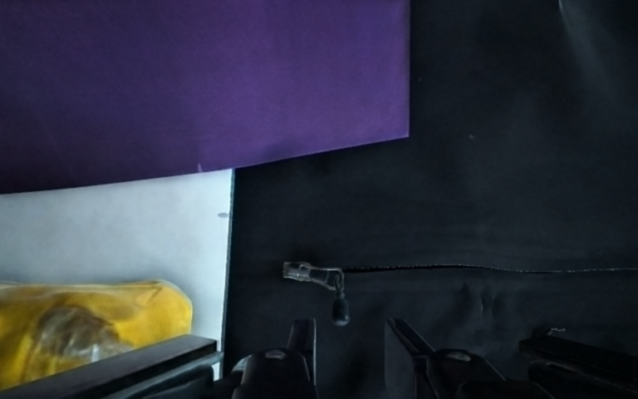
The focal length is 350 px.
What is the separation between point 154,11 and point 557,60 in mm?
186

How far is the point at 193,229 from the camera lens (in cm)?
16.0

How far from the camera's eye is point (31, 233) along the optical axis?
0.160 metres

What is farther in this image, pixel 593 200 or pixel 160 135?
pixel 593 200

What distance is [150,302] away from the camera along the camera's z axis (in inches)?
5.12

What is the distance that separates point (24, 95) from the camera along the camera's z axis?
0.140 meters

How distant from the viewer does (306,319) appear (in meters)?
0.115

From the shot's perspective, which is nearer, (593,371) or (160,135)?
(593,371)

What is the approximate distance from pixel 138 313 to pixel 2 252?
0.094m

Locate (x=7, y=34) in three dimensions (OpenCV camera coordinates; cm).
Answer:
(-11.4, -6.0, 12.9)

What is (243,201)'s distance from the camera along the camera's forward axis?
0.180 m

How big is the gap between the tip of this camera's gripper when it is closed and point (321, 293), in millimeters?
49

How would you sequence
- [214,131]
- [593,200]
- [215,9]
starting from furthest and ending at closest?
[593,200]
[214,131]
[215,9]

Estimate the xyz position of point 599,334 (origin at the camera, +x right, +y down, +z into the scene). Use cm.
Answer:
(13.3, 6.4, 16.7)

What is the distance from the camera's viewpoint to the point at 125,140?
152 mm

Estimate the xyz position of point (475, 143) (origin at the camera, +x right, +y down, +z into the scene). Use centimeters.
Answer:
(7.9, -2.8, 17.8)

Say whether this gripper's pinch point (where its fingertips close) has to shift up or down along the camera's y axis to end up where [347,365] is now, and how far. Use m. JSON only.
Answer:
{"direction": "down", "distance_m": 0.027}

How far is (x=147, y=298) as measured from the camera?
5.16 inches

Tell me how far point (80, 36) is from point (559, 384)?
0.176m

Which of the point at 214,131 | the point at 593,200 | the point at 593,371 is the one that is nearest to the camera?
the point at 593,371

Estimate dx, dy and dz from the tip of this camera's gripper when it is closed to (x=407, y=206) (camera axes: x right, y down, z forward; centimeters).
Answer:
(3.3, -4.6, 5.4)

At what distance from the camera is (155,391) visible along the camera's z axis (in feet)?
0.192

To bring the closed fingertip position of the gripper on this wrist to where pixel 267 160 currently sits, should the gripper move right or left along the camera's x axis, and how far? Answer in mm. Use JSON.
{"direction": "left", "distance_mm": 34}

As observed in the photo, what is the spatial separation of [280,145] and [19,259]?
0.128 meters
